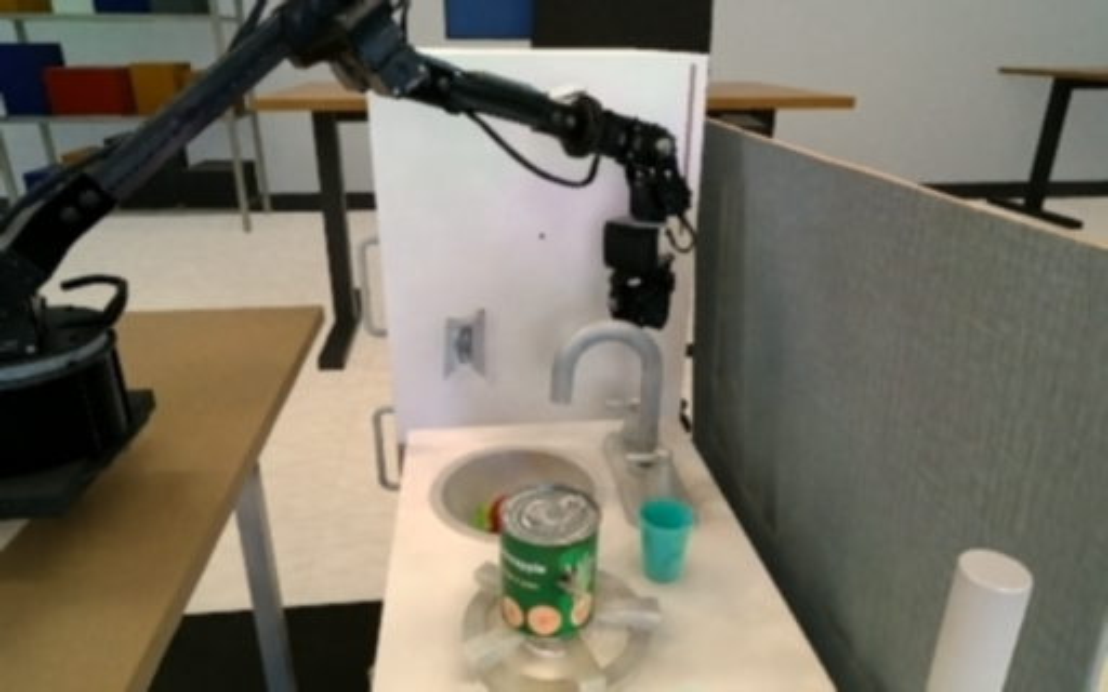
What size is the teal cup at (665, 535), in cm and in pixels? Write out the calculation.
Real size ≈ 6.2 cm
Edges: (665, 500), (665, 583)
Size in pixels = 583 − 500 = 83 px
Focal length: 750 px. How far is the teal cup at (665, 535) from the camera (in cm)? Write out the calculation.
Depth = focal length × real size ÷ size in pixels = 750 × 6.2 ÷ 83 = 56.0 cm
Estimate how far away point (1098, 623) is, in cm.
33.2
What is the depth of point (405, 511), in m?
0.658
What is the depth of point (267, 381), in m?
0.682
